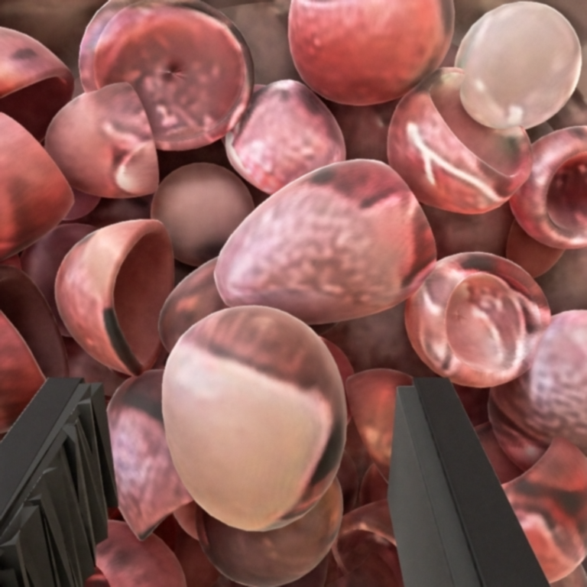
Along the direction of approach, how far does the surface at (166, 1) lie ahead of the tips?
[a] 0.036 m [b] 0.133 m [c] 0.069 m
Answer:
c
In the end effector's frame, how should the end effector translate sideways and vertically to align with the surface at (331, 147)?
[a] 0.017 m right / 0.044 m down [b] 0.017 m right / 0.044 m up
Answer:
b
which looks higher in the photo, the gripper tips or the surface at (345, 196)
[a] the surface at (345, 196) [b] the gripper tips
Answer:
a
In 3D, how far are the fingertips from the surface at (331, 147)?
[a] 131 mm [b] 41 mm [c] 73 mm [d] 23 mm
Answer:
c
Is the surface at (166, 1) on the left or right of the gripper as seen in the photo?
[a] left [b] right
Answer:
a
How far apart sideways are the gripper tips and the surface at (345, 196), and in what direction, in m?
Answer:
0.019 m right
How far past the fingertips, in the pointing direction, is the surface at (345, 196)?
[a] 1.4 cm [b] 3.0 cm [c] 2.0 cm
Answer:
b
